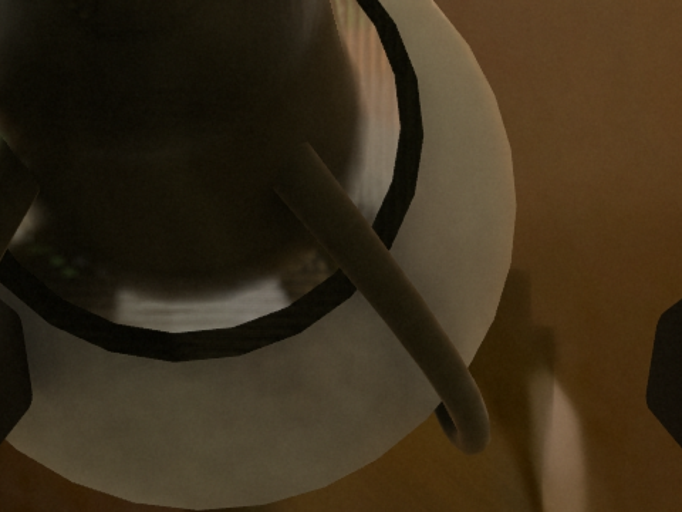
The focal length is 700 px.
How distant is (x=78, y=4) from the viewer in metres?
0.044

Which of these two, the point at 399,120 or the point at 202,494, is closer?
the point at 399,120

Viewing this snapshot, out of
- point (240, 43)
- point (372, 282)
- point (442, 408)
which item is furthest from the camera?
point (442, 408)

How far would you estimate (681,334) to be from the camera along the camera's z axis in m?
0.075

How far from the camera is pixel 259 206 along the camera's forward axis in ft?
0.199

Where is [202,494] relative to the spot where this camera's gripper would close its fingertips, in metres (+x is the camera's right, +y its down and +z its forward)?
(-0.020, 0.023, 0.019)

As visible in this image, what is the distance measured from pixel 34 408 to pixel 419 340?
0.049 metres

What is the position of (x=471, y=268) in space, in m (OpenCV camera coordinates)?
(0.018, 0.002, 0.095)

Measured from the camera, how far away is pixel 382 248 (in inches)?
2.70

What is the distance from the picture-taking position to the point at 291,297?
0.075m

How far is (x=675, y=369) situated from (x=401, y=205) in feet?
0.114

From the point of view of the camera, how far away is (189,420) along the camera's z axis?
84 mm

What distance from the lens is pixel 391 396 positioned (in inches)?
3.76

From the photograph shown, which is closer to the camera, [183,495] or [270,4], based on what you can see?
[270,4]

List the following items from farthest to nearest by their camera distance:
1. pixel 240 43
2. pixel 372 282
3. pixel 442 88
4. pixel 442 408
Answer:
pixel 442 408 → pixel 442 88 → pixel 372 282 → pixel 240 43

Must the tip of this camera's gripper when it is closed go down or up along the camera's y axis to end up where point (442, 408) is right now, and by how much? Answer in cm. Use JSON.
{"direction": "down", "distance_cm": 1.8}

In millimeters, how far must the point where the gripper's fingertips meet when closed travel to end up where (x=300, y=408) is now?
10

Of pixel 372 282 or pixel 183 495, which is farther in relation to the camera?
pixel 183 495

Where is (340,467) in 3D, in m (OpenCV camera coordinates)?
(0.000, 0.032, 0.106)

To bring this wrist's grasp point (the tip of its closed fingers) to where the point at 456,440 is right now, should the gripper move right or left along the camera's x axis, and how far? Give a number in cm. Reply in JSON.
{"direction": "right", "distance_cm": 2.0}

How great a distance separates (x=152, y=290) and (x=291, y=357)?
0.019 m

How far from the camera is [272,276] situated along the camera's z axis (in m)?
0.073

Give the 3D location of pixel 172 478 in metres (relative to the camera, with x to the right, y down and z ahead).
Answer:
(-0.023, 0.031, 0.096)

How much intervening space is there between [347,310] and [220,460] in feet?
0.089

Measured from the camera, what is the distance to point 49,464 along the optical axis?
10.4cm

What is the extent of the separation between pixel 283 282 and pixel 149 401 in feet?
0.078
